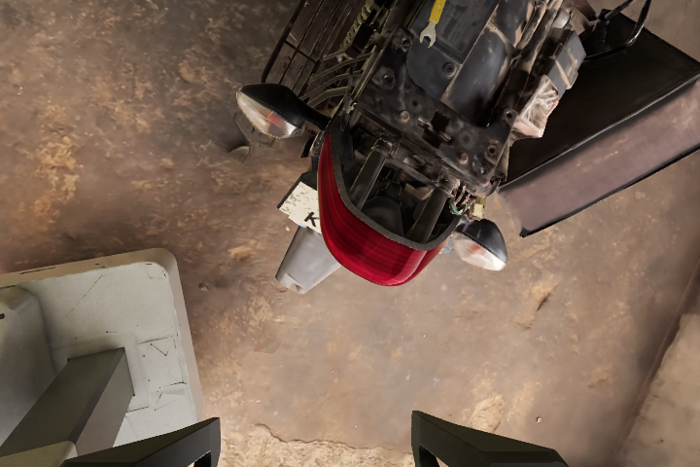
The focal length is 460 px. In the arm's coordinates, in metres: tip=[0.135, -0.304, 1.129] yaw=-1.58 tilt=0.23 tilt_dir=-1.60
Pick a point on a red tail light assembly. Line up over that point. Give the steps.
Red tail light assembly: pixel (356, 202)
Spot straight below the gripper: (233, 207)
Error right in the picture ≈ 0.114 m
Error up in the picture ≈ 0.067 m
Picture right, in the arm's axes = (cos(yaw), sin(yaw)) = (cos(-1.58), sin(-1.58)) = (-0.009, -1.000)
Picture up, in the arm's axes = (-sin(yaw), cos(yaw)) = (1.000, -0.009)
Move = error right · picture right + error up · picture up = 0.114 · (-0.009, -1.000) + 0.067 · (1.000, -0.009) = (0.066, -0.115) m
Goal = tip + move = (0.135, -0.304) + (0.066, -0.115) = (0.201, -0.419) m
Length of the move = √(0.066² + (-0.115)²) = 0.133 m
Lined up before the move (within 0.02 m)? 0.133 ≥ 0.02, so no
